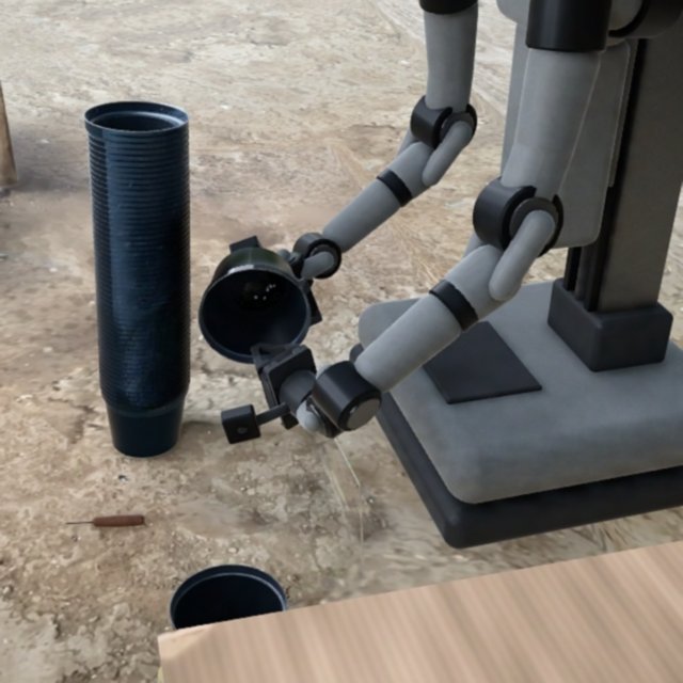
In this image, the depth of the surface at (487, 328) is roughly 1.65 m.
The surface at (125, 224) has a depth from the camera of 1.48 m.
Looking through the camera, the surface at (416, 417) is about 1.51 m away.
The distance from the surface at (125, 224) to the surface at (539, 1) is 0.67 m.
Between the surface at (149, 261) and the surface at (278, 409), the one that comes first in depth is the surface at (278, 409).
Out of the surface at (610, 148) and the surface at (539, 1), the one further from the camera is the surface at (610, 148).
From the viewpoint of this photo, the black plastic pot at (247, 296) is 1.43 m away.
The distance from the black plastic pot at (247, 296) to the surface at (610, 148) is 0.52 m.
